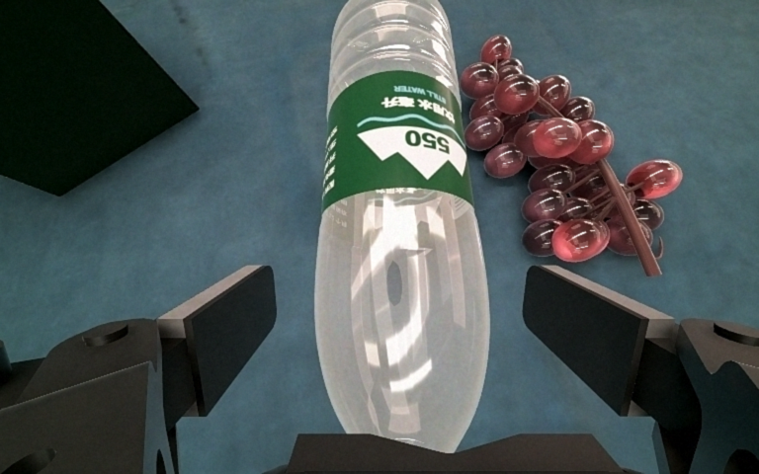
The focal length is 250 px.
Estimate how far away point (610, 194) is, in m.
0.128
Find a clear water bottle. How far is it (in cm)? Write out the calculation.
Location: (379, 196)
Edge pixels: (320, 226), (478, 226)
Size in pixels = 478 - 320 = 158 px
Actual size ≈ 5.4 cm
Depth = focal length * actual size / size in pixels = 250 * 5.4 / 158 = 8.5 cm
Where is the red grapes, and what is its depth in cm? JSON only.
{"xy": [593, 188], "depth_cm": 13.4}
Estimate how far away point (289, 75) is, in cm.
18.0
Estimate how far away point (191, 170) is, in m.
0.155
